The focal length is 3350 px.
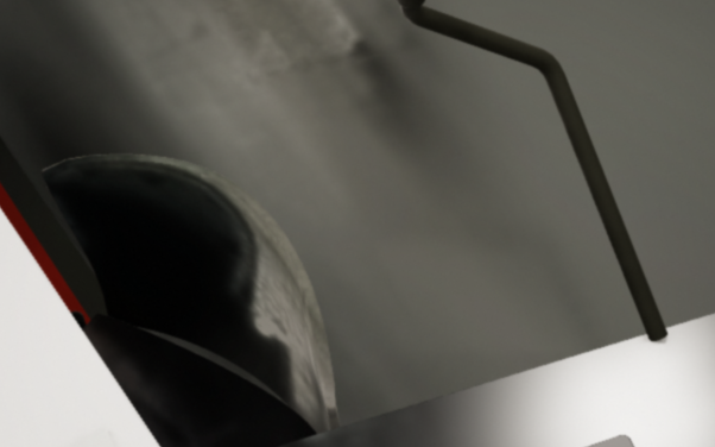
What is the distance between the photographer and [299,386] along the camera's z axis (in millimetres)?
4191

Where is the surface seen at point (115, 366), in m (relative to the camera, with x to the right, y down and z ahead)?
(-0.309, 0.183, 4.288)

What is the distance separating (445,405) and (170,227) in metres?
0.460

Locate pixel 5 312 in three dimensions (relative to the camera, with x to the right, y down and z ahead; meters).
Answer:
(-0.420, 0.106, 4.001)

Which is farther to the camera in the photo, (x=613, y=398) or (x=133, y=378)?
(x=133, y=378)

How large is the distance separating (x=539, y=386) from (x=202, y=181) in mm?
488

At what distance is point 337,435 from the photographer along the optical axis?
389.3 centimetres

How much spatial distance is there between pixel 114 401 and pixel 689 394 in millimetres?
673

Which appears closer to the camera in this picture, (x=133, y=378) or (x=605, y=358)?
(x=605, y=358)

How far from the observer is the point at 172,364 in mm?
4288

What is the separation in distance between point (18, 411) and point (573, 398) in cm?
64.9

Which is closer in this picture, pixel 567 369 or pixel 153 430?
pixel 567 369

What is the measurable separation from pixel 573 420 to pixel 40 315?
0.647 metres

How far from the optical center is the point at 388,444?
3.885m

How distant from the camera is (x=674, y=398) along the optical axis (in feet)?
12.842

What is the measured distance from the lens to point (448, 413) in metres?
3.908

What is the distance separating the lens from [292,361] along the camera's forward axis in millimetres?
4175

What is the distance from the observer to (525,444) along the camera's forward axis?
3.883 meters

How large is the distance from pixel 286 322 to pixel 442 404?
0.293 m

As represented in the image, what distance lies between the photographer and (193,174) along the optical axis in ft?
13.321

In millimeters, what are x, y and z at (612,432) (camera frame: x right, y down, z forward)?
(296, 242, 3890)
